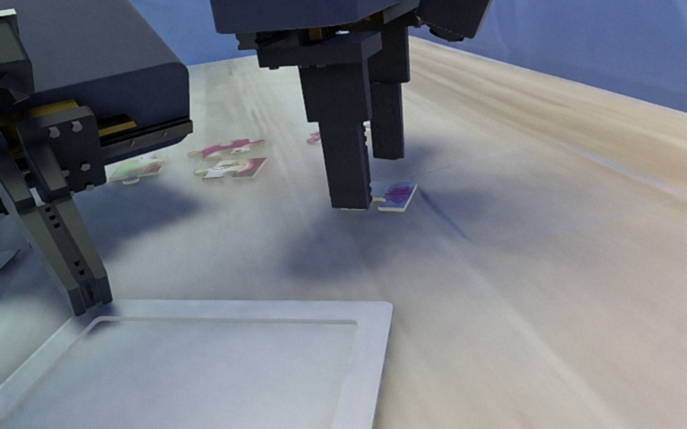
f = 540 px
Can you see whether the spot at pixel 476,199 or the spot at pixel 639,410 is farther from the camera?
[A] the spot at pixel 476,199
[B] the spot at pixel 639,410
[A] the spot at pixel 476,199
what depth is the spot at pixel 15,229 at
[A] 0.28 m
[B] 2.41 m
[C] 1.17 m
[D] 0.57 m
[A] 0.28 m
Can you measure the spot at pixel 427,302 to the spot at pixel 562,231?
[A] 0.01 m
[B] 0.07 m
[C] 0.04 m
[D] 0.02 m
[B] 0.07 m
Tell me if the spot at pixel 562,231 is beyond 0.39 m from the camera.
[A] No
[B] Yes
[A] No
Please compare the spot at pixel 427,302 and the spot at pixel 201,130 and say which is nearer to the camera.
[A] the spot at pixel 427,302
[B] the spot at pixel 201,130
[A] the spot at pixel 427,302
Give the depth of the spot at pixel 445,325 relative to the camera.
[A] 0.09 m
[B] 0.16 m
[B] 0.16 m
